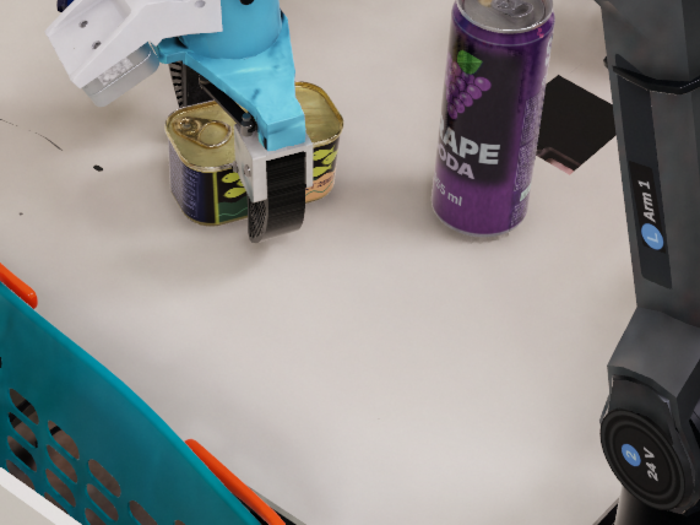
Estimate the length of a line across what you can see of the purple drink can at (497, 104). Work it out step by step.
Real span ≈ 5.6 cm
Endpoints: (442, 97), (541, 111)
Apparent span = √((541 − 442)² + (111 − 97)²) = 100 px
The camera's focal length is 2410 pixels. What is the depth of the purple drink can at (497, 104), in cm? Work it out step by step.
Depth = focal length × real span ÷ apparent span = 2410 × 5.6 ÷ 100 = 135.0 cm
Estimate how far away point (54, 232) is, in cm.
137.4
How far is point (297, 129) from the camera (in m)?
1.279
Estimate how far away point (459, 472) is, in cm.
125.8
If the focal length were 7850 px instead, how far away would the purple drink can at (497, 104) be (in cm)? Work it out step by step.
Depth = focal length × real span ÷ apparent span = 7850 × 5.6 ÷ 100 = 439.6 cm
